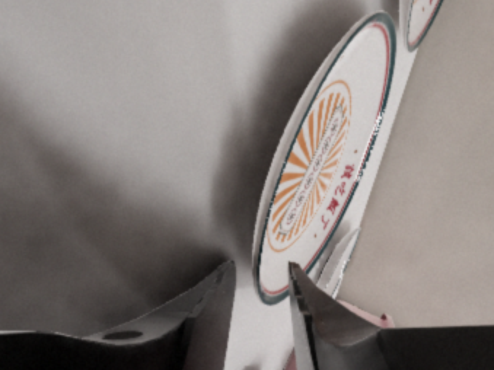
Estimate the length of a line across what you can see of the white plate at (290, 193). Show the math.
Real size ~ 15.1 cm
Edges: (259, 301), (384, 11)
Apparent size = sqrt((384 - 259)**2 + (301 - 11)**2) = 316 px
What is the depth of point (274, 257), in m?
0.171
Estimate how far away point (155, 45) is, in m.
0.064
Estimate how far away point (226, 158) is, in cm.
10.4
